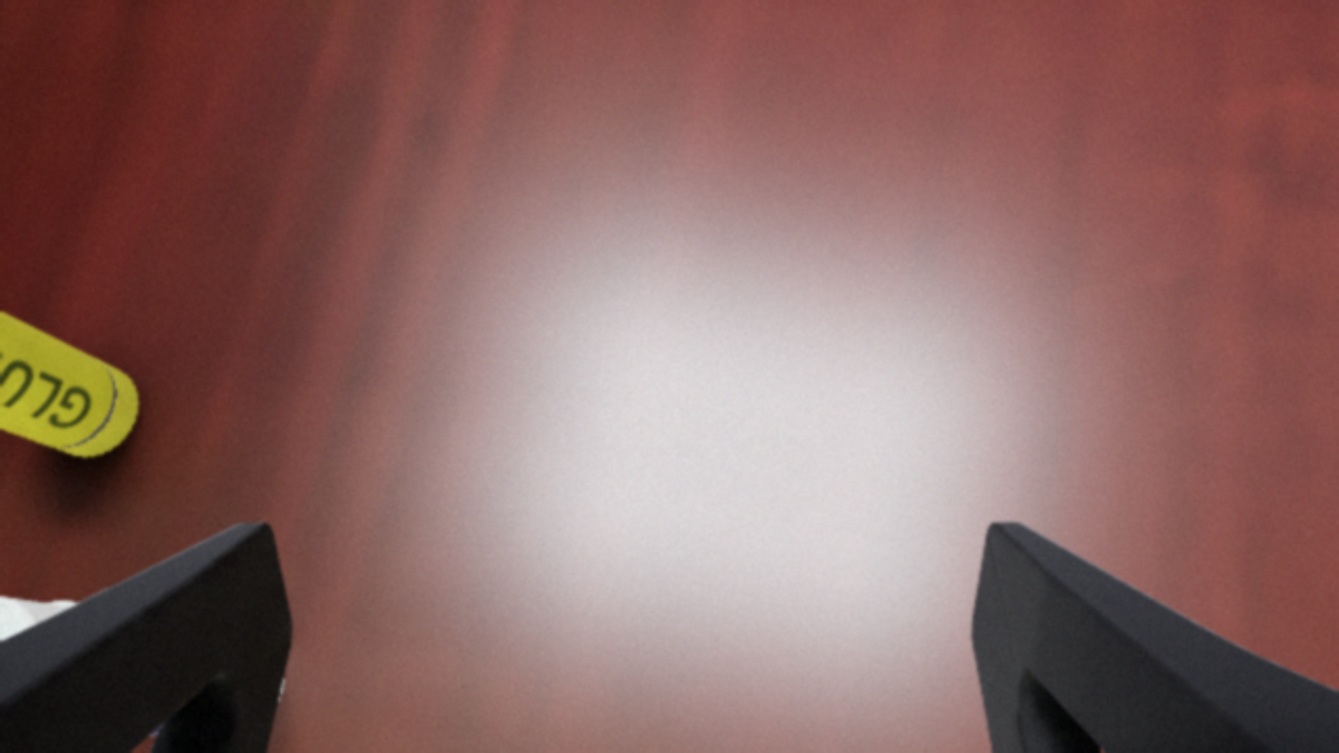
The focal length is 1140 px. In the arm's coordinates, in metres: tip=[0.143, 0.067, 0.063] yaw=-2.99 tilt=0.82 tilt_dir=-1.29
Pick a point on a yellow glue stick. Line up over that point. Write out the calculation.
Yellow glue stick: at (57, 398)
Spot straight below the gripper: (745, 661)
Offset right in the image ≈ -0.161 m
Offset up in the image ≈ 0.060 m
Image right, in the arm's axes = (cos(yaw), sin(yaw)) = (cos(-2.99), sin(-2.99)) = (-0.989, -0.151)
Image up, in the arm's axes = (-sin(yaw), cos(yaw)) = (0.151, -0.989)
Move = offset right × image right + offset up × image up = -0.161 × (-0.989, -0.151) + 0.060 × (0.151, -0.989) = (0.168, -0.035) m
Goal = tip + move = (0.143, 0.067) + (0.168, -0.035) = (0.311, 0.032) m
Distance to move = √(0.168² + (-0.035)²) = 0.172 m
Lined up before moving (within 0.02 m)? 0.172 ≥ 0.02, so no
